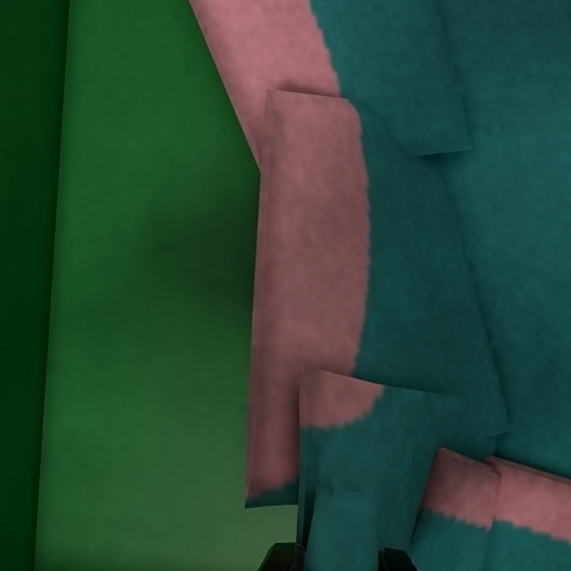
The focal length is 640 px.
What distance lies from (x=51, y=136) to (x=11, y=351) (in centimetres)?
6.2

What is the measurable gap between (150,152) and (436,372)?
10.2 cm

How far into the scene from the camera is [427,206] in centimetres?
16.3

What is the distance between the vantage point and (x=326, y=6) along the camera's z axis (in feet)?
0.551

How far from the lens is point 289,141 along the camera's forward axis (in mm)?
149

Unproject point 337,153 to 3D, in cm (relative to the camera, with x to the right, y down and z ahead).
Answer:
(1.2, -3.1, 15.4)

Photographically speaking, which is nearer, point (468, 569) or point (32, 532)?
point (468, 569)

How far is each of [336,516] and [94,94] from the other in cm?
14.3

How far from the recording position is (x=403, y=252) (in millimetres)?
156

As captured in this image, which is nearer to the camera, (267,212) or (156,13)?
(267,212)

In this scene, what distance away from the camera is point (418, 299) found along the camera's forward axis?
154 millimetres

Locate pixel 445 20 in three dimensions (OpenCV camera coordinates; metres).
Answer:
(0.042, -0.069, 0.170)

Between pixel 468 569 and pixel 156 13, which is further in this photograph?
pixel 156 13

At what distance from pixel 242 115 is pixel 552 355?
0.325 ft

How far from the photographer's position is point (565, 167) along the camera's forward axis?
16.3 cm

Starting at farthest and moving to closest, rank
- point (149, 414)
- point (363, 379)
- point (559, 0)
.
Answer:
point (149, 414), point (559, 0), point (363, 379)

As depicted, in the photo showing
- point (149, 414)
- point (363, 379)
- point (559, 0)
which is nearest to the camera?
point (363, 379)

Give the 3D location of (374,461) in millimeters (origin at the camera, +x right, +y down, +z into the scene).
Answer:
(16, 32, 115)

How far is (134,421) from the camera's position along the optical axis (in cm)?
18.7

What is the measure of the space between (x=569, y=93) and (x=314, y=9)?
0.068 meters

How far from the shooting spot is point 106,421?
0.188 metres

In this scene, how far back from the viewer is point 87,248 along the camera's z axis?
191 millimetres

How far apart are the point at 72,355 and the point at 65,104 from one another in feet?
0.237
